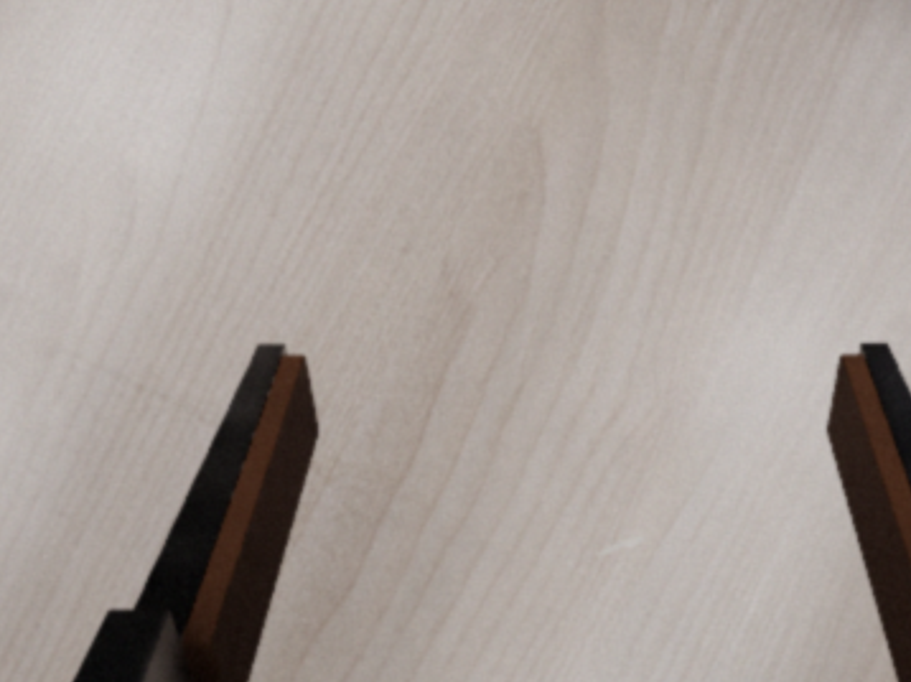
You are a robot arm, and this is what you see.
Would you say point (617,543) is left or right of the gripper? Tell me briefly.
=> For alignment with point (617,543), the direction of travel is right.
Give the horizontal offset in the image from the fingertips to point (624,360). Give it in meters. Tell me briefly.
=> For the fingers to line up with point (624,360), the hand should shift 0.015 m right.
if the hand moves 0.05 m straight ahead, does it still fall short of point (624,360)
=> Yes
Tool tip moves 0.2 m along its heading. Still short of point (617,543) afterwards?
=> No
